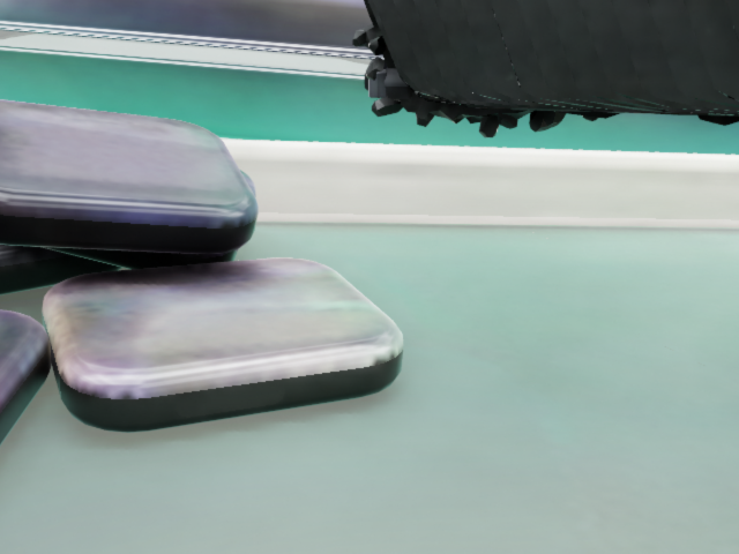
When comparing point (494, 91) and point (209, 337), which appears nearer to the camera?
point (494, 91)

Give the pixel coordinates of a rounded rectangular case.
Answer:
[249,331]

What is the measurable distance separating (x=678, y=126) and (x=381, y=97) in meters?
0.173

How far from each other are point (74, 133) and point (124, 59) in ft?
0.356

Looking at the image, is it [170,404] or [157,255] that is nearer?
[170,404]

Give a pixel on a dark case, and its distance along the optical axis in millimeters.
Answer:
(177, 181), 132 millimeters

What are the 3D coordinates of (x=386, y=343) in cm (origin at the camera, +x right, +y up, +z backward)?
(0.2, -0.9, -11.5)

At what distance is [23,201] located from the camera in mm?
116

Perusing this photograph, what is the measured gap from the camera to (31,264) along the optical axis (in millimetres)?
140

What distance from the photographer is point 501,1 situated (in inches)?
2.50

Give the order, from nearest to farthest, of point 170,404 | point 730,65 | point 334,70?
point 730,65 → point 170,404 → point 334,70

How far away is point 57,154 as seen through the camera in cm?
13.0

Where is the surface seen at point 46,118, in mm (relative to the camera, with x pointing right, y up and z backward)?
(-52, 26, -140)

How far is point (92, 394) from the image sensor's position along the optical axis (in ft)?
0.330

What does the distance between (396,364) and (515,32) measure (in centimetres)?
6.1

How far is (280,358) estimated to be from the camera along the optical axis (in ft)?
0.355

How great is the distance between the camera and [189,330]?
4.45 inches

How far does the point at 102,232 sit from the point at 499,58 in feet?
0.244

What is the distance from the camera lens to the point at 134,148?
5.48 inches
